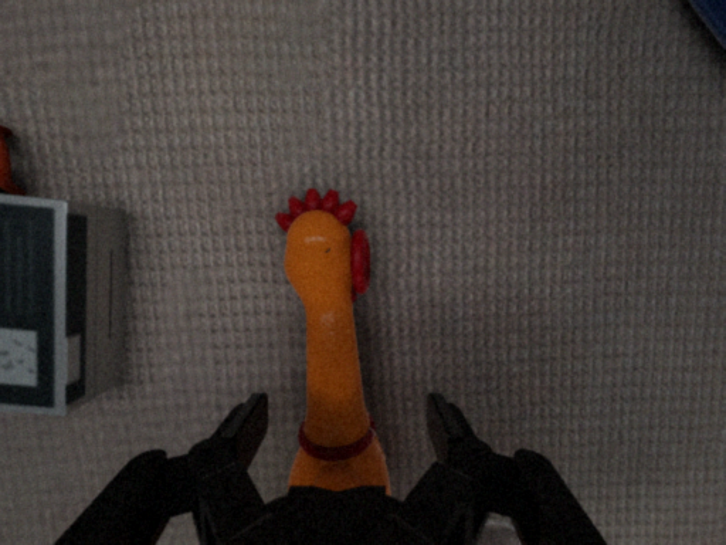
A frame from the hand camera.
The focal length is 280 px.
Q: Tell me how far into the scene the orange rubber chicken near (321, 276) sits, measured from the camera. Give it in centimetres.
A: 15.8 centimetres.
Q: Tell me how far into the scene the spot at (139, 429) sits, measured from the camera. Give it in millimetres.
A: 208 millimetres.
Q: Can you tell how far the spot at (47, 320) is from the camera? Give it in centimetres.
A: 15.8 centimetres.
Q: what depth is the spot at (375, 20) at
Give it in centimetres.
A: 18.5 centimetres.
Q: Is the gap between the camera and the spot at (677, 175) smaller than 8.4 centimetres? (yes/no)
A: No.
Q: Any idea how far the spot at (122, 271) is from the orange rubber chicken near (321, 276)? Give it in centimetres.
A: 14.6 centimetres.
